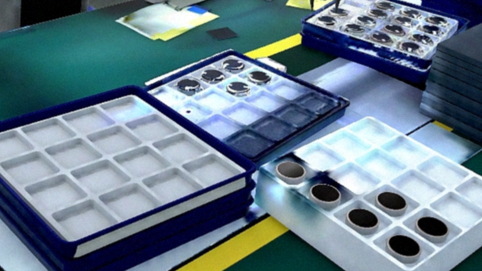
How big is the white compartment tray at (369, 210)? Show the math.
Real size ≈ 27.7 cm
Edge pixels: (309, 143), (464, 258)
Size in the image = √((464 - 309)² + (258 - 143)²) = 193 px
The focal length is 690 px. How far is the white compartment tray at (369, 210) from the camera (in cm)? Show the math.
Depth = focal length × real size / size in the image = 690 × 27.7 / 193 = 99.0 cm
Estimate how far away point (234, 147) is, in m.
1.109
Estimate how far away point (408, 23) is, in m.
1.540
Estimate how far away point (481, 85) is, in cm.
118.7
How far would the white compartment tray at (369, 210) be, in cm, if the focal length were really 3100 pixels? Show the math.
Depth = focal length × real size / size in the image = 3100 × 27.7 / 193 = 444.9 cm
